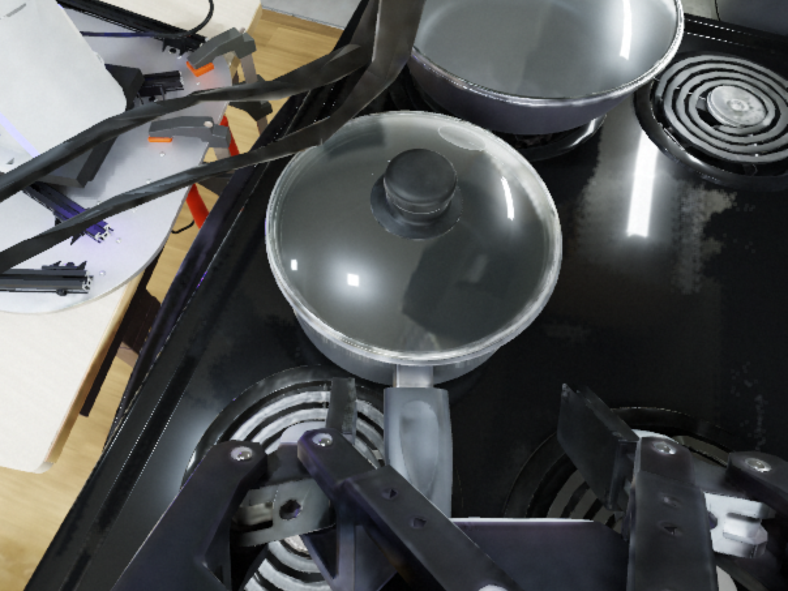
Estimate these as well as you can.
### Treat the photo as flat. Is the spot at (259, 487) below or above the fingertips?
below

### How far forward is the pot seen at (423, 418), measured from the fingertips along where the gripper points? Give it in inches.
about 3.2 inches

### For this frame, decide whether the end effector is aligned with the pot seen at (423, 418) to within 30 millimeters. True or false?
false

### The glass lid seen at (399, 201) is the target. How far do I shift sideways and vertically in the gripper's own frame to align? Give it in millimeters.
left by 12 millimeters; up by 62 millimeters

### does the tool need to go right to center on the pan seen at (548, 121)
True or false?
true

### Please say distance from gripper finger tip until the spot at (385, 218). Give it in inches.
about 5.6 inches

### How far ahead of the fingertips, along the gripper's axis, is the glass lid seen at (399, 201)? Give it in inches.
about 4.5 inches

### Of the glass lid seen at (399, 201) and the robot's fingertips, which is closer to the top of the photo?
the glass lid seen at (399, 201)

